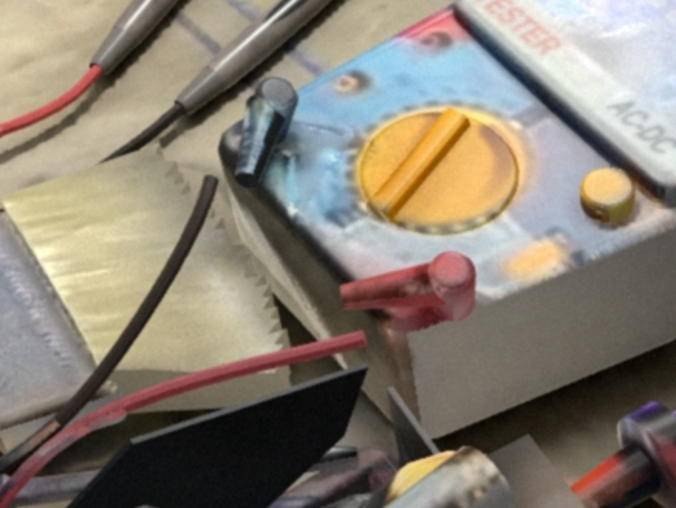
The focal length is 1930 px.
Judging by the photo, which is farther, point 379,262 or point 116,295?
point 116,295

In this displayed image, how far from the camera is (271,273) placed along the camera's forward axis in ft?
1.660

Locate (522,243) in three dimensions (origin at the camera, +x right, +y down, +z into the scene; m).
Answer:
(0.044, -0.002, 0.462)

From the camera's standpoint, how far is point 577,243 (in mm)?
460

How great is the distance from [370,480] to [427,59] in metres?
0.115

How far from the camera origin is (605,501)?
1.473 feet

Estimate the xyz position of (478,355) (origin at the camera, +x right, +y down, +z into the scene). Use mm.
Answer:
(34, 24, 464)

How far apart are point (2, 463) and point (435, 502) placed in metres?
0.188

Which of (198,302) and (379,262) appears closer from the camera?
(379,262)

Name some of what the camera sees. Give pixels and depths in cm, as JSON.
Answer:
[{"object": "analog multimeter", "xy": [471, 265], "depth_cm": 43.8}, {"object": "dark cable", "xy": [109, 361], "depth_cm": 45.7}]

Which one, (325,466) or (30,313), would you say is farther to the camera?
(30,313)

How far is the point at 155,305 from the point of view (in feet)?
1.500

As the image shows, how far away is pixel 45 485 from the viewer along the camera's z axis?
0.459 m

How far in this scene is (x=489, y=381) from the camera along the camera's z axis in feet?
1.551

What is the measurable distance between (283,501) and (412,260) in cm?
6.5

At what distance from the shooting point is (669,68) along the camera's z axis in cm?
48.5

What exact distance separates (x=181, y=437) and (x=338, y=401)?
0.039 meters

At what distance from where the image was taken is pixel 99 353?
48.2 cm
